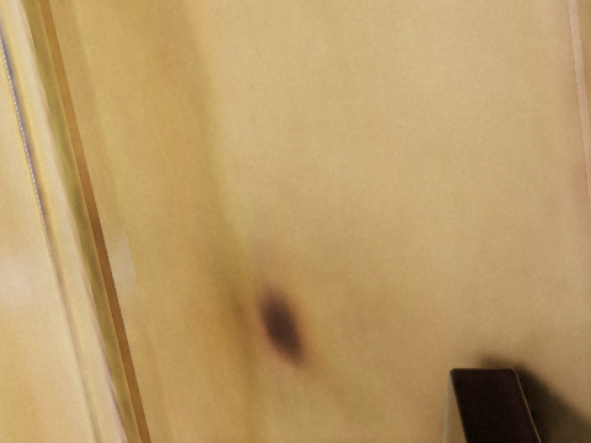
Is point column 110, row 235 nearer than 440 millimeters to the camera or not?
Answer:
Yes.
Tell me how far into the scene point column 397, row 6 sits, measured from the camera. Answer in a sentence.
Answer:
Point column 397, row 6 sits about 97 millimeters away.
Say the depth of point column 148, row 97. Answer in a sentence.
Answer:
It's about 146 millimeters away.
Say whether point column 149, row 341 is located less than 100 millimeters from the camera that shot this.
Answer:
No.
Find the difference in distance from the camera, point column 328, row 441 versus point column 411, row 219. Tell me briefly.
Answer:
27 millimeters more distance.
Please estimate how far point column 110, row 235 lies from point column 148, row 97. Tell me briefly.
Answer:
Just about 47 millimeters.
